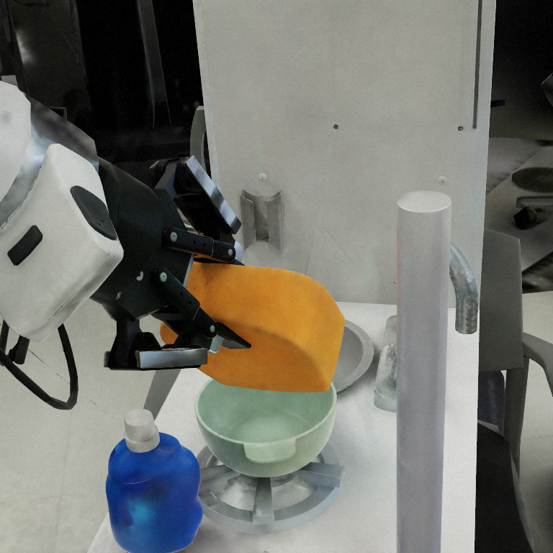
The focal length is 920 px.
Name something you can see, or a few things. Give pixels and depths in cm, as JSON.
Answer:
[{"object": "blue detergent bottle", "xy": [169, 483], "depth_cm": 68.4}, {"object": "tap spout", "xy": [464, 321], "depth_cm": 81.3}, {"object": "white panel", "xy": [203, 114], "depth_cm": 100.9}]

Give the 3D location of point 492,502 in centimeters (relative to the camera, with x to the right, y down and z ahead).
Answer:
(32.1, 33.7, 136.4)

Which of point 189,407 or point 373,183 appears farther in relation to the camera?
point 373,183

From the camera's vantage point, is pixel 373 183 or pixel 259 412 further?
pixel 373 183

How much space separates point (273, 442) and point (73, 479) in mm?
1511

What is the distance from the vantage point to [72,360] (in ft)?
1.97

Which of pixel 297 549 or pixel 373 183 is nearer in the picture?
pixel 297 549

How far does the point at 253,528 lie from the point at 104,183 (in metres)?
0.37

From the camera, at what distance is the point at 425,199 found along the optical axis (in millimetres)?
426

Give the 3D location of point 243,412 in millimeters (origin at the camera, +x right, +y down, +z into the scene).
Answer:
(-29, 122, 821)

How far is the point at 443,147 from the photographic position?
94.2 centimetres

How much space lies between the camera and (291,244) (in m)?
1.03

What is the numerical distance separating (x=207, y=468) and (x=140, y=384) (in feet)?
5.47

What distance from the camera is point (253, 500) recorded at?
76.0cm

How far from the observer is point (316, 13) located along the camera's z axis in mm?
902

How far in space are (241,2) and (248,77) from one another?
7.6 cm

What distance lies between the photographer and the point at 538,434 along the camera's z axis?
2.16 m

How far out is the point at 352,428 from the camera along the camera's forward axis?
2.790 feet
